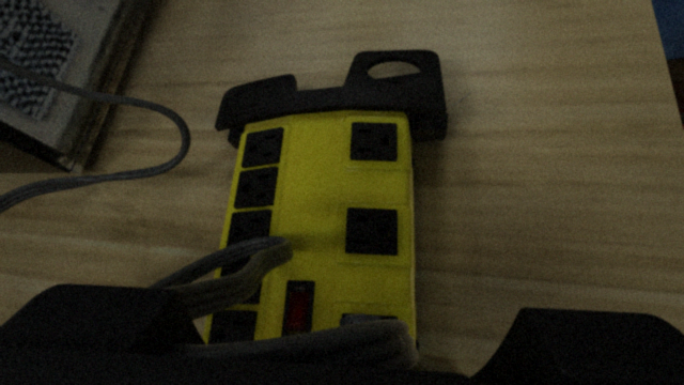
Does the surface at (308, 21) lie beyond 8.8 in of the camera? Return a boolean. true
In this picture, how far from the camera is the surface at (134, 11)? 14.2 in
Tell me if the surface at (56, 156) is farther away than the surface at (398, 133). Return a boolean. true
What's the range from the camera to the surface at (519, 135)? 9.7 in
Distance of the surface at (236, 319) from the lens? 7.5 in
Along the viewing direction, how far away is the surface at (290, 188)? 8.5 in
